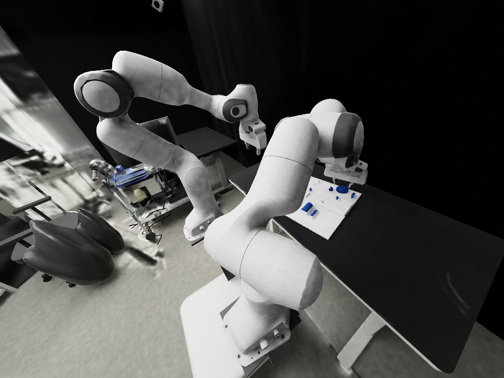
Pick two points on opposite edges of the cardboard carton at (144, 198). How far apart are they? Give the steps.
True span ≈ 24.1 cm
Edges: (138, 188), (149, 205)
Span in the image = √((149 − 138)² + (205 − 188)²) = 20 px
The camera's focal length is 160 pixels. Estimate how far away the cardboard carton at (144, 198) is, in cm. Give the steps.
Depth = focal length × true span ÷ span in the image = 160 × 24.1 ÷ 20 = 192.8 cm
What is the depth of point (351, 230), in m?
0.722
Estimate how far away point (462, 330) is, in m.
0.436
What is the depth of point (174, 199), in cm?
193.7
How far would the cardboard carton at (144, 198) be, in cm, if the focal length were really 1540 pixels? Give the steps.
Depth = focal length × true span ÷ span in the image = 1540 × 24.1 ÷ 20 = 1855.7 cm
